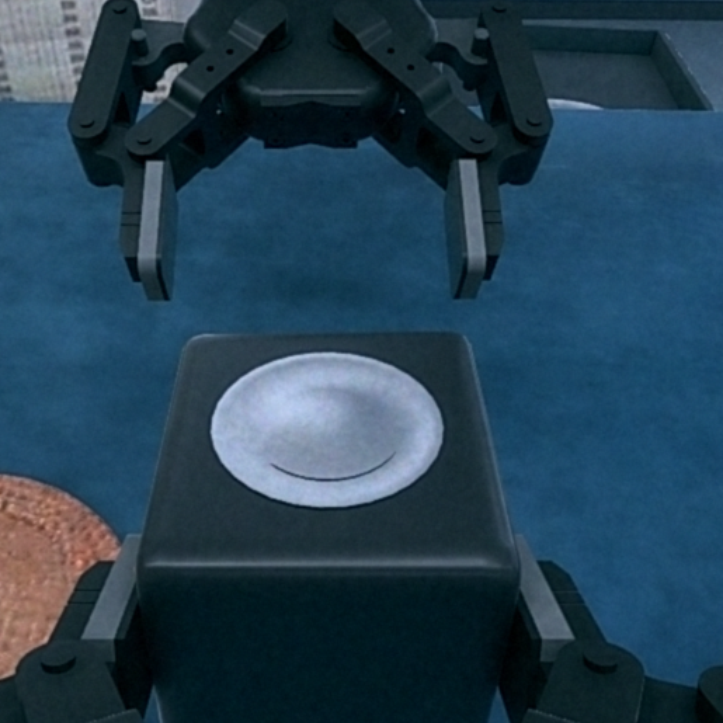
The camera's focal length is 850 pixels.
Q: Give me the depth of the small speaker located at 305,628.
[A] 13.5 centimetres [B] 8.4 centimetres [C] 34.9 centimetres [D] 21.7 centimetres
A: [A] 13.5 centimetres
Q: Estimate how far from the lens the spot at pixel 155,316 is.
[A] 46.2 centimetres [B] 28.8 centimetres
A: [A] 46.2 centimetres
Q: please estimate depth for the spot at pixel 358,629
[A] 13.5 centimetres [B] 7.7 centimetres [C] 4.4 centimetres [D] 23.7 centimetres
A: [A] 13.5 centimetres
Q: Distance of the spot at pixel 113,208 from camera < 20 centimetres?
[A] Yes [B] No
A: [B] No
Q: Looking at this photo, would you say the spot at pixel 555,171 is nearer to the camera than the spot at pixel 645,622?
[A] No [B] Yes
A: [A] No
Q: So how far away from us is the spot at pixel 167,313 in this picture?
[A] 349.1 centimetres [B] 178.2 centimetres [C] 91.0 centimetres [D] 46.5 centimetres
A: [D] 46.5 centimetres
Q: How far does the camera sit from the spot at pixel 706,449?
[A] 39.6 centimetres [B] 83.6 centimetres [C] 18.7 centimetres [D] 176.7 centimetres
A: [A] 39.6 centimetres
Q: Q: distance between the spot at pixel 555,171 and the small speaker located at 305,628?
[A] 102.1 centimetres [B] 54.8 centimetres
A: [B] 54.8 centimetres
